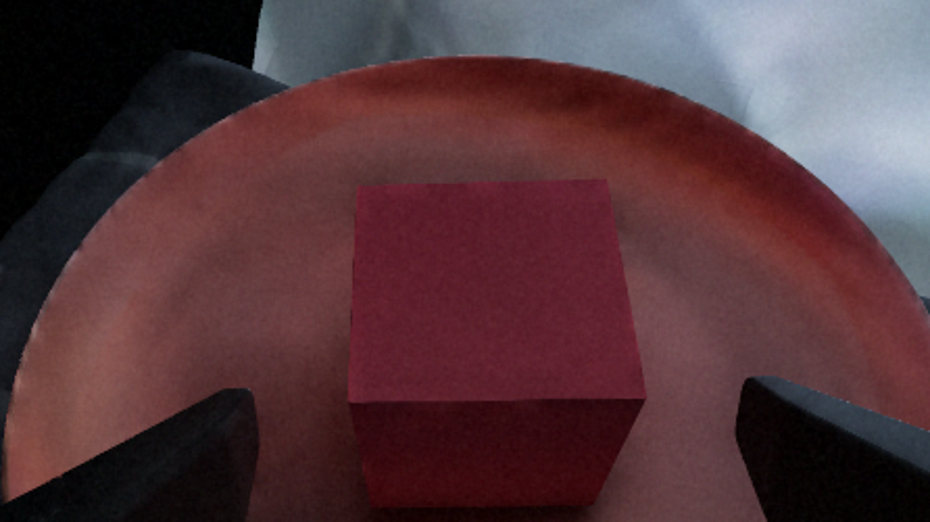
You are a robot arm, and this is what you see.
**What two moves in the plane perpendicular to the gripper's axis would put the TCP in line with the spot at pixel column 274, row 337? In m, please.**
0.050 left and 0.021 down

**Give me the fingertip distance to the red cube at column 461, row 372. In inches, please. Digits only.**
0.6

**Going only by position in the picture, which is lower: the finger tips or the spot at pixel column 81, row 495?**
the spot at pixel column 81, row 495

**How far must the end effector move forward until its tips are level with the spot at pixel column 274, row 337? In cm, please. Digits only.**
7.8

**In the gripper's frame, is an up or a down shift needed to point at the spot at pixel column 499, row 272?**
up

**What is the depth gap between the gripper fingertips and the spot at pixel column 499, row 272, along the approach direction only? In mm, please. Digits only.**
32

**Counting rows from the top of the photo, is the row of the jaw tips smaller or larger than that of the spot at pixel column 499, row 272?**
larger

